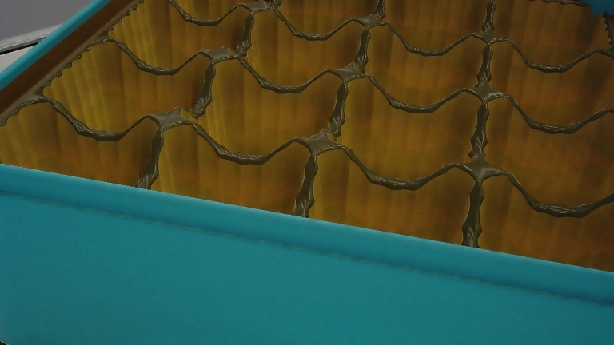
Depth-wise, the spot at (x=225, y=85) exceeds the spot at (x=149, y=327) by 0.059 m.
The estimated depth of the spot at (x=188, y=128) from the camera is 0.205 m.
The spot at (x=337, y=282) appears at a camera distance of 0.160 m.
